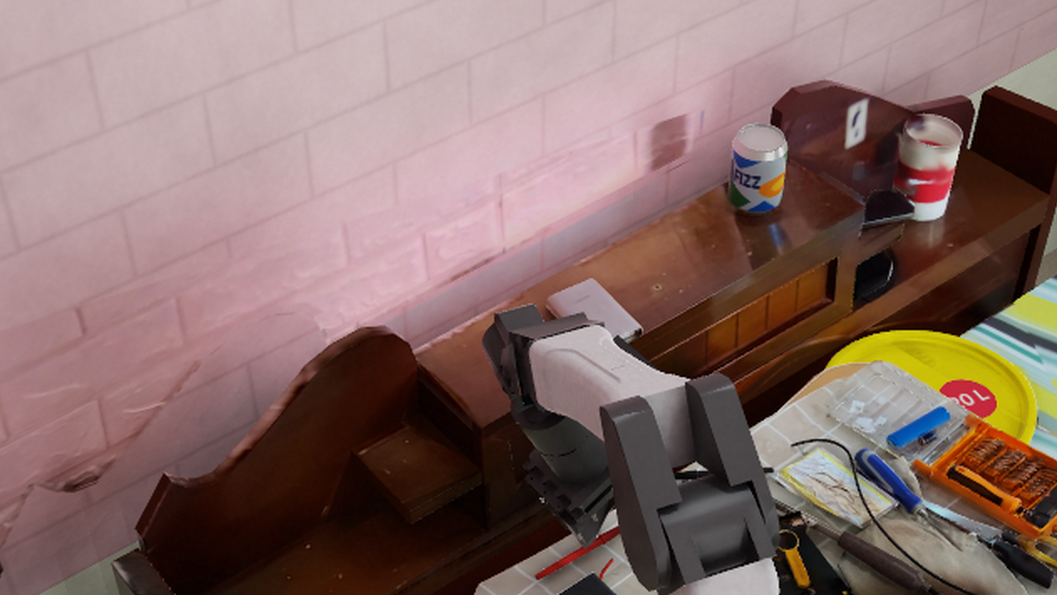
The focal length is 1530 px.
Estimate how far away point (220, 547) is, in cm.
160.1
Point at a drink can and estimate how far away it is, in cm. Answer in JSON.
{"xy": [746, 176], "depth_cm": 177.5}
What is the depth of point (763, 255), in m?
1.756
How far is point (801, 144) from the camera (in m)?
1.927
